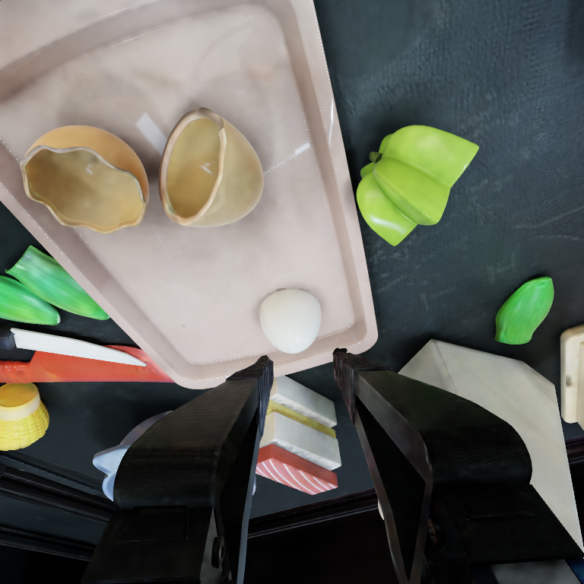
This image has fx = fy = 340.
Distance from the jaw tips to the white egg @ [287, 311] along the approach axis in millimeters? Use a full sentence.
Along the tool axis, the white egg @ [287, 311] sits beyond the tool tip by 54 millimetres.
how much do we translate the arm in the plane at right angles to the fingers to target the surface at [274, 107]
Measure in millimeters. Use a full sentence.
The horizontal and vertical correction to target the surface at [274, 107] is 11 millimetres left and 98 millimetres up.
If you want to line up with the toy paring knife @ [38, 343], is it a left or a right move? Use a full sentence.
Aligning the TCP with the toy paring knife @ [38, 343] requires a shift to the left.
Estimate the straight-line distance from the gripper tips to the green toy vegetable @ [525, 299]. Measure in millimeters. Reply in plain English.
Distance from the fingertips to the green toy vegetable @ [525, 299]: 165 millimetres.
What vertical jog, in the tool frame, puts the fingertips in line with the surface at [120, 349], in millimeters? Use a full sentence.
For the arm to point straight at the surface at [120, 349], its up/down shift in the tool frame is 47 millimetres down.
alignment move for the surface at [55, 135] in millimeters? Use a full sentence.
For a straight-on approach to the surface at [55, 135], shift the end effector 86 millimetres left and 87 millimetres up.
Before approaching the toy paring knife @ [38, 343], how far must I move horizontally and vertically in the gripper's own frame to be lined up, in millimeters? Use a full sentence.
The alignment correction needed for the toy paring knife @ [38, 343] in the end effector's frame is 167 millimetres left and 35 millimetres down.
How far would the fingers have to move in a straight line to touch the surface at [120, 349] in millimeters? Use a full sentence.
Right now, the surface at [120, 349] is 153 millimetres from the gripper tips.
